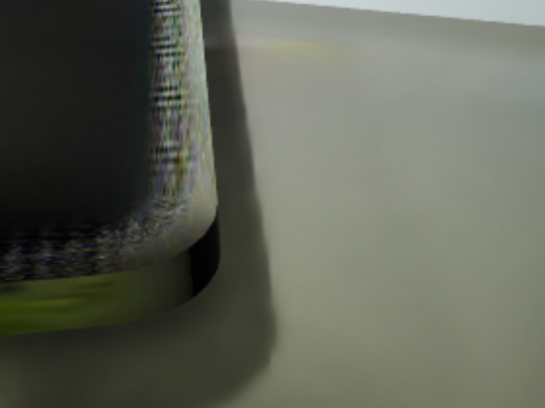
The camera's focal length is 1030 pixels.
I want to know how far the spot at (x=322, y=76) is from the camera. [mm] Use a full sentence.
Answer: The distance between the lens and the spot at (x=322, y=76) is 188 millimeters.
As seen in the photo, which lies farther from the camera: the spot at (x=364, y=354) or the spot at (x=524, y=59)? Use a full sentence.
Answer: Of the spot at (x=364, y=354) and the spot at (x=524, y=59), the one farther from the camera is the spot at (x=524, y=59).
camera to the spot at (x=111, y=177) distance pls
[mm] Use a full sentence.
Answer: The spot at (x=111, y=177) lies at roughly 139 millimeters from the camera.
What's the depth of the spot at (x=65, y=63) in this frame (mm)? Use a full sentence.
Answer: The spot at (x=65, y=63) lies at roughly 168 millimeters from the camera.
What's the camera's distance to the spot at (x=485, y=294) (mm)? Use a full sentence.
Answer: The camera sees the spot at (x=485, y=294) at a depth of 136 millimeters.
